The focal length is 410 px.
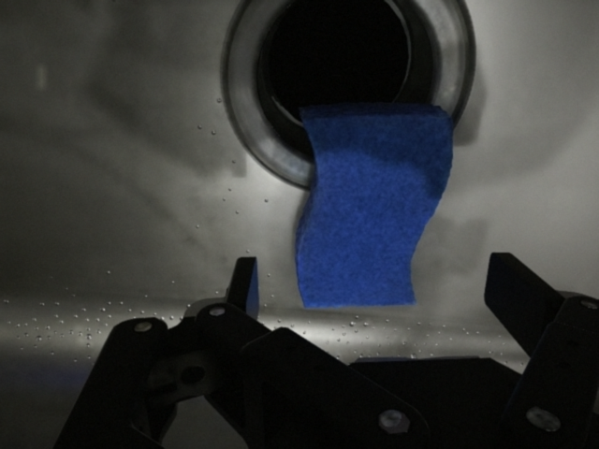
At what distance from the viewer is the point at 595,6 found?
179 millimetres

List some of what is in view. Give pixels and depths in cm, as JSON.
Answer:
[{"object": "blue sponge", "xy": [341, 233], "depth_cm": 21.7}]

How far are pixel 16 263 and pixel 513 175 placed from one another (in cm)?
28.7

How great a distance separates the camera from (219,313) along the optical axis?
110mm

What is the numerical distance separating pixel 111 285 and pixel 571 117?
271mm

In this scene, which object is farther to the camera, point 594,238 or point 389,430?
point 594,238

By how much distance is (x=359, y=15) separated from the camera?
0.733ft

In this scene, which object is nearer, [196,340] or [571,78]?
[196,340]

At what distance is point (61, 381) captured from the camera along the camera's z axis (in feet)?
0.828

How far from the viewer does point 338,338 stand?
279 mm

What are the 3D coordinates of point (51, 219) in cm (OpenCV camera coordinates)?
(-13.7, -0.3, 22.8)

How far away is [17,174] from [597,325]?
251mm

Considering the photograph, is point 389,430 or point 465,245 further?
point 465,245

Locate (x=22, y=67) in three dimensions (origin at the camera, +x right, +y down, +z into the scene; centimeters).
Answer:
(-12.4, -7.0, 18.5)

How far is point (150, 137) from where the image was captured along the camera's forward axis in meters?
0.208

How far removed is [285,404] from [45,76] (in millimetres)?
181

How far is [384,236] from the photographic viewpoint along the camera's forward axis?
218mm

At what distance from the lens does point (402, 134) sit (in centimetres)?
19.6
